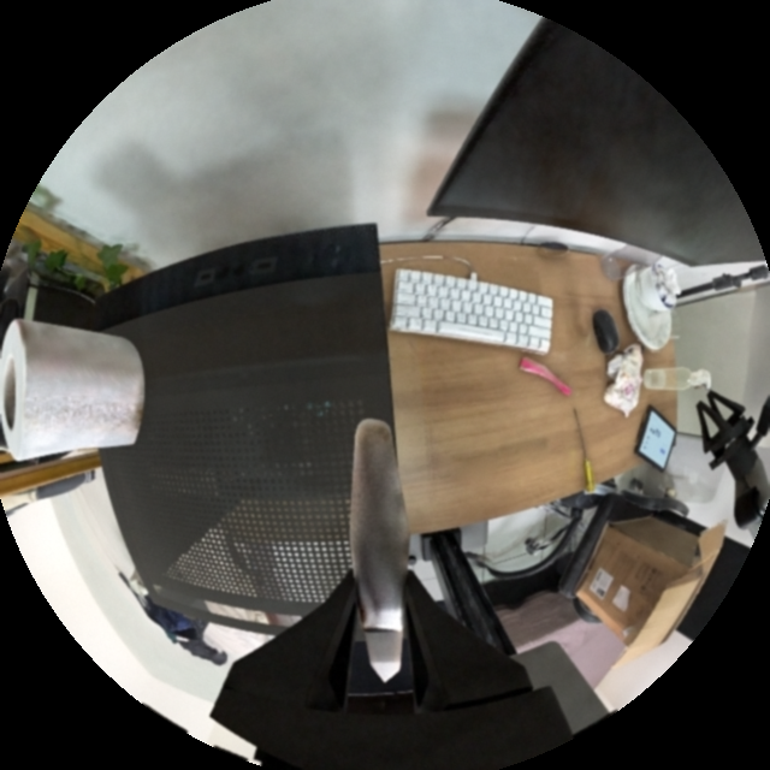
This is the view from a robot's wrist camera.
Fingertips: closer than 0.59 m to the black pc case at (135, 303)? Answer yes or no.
Yes

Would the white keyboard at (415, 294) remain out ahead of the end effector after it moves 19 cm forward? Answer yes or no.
Yes

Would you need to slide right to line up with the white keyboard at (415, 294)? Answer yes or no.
Yes

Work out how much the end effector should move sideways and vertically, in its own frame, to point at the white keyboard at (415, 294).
Right by 0.051 m and up by 0.192 m

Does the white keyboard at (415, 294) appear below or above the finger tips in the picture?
Above

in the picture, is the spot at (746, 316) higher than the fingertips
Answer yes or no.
Yes

